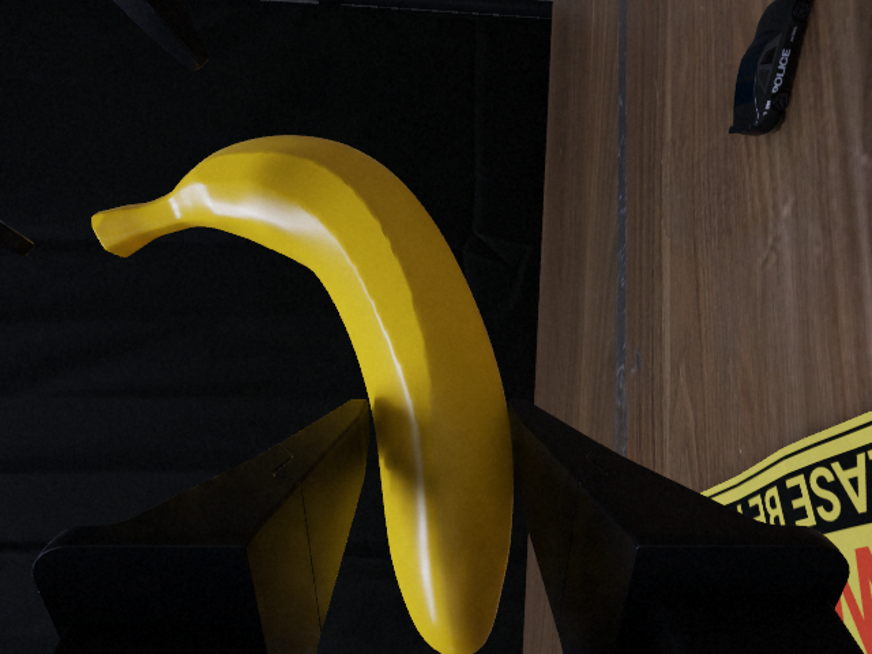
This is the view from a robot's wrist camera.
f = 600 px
Q1. does the black toy car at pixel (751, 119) fall within 18 inches of gripper tips
Answer in JSON.
A1. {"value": true}

